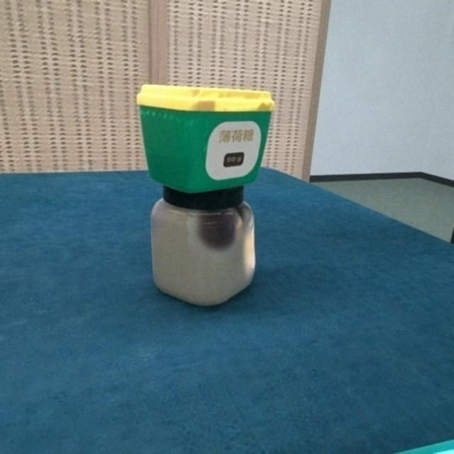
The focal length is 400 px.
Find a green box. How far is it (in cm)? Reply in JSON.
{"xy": [218, 126], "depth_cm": 26.8}
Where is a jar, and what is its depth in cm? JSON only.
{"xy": [201, 269], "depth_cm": 30.6}
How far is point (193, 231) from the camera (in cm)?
29.8
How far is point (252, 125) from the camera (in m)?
0.29
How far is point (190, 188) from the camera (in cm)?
27.8
